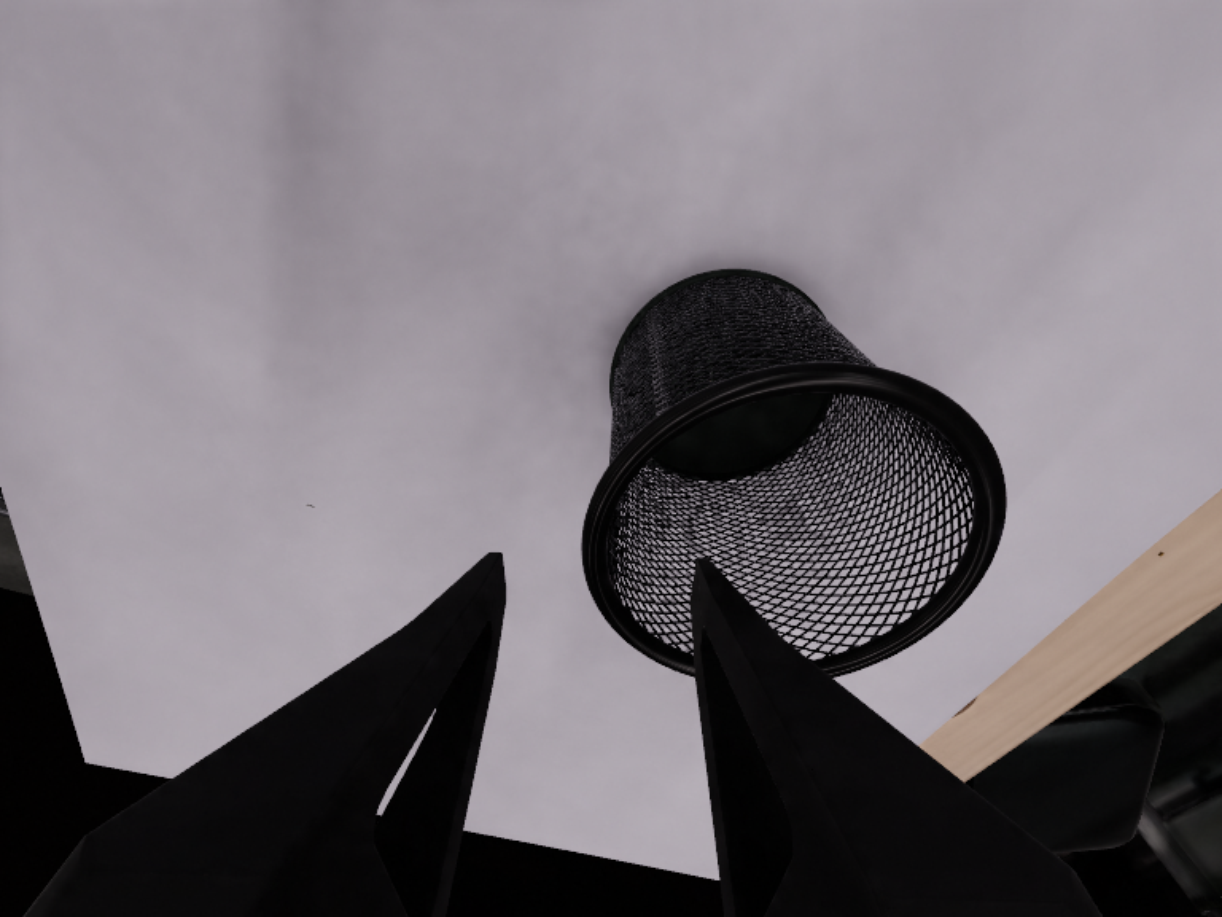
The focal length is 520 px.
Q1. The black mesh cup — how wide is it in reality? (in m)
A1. 0.103 m

